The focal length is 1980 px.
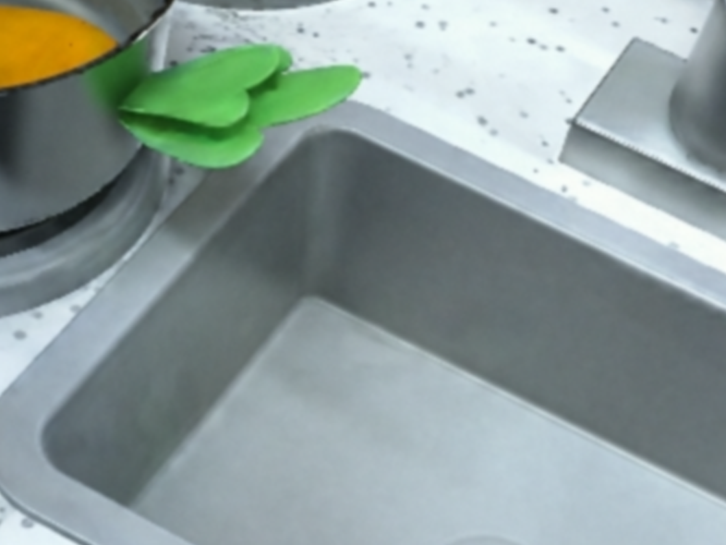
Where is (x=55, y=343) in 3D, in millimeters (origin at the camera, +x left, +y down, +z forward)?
(82, 19, 532)

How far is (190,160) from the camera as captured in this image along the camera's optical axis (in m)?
0.500

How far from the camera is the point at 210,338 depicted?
591mm

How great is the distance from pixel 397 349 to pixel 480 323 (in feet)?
0.104

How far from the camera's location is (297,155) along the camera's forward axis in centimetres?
60.2

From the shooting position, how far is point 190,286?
1.854 ft

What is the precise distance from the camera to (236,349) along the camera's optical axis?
61.3 centimetres

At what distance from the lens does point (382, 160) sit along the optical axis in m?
0.607

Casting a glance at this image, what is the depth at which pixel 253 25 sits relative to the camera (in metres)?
0.638

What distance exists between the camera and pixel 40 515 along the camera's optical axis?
1.617 ft

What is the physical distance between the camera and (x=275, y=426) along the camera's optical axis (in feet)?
2.001

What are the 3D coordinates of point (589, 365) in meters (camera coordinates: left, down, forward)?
(-0.070, 0.029, 0.610)

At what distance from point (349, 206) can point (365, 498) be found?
0.093m

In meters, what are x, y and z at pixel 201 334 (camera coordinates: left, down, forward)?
(0.048, 0.018, 0.584)
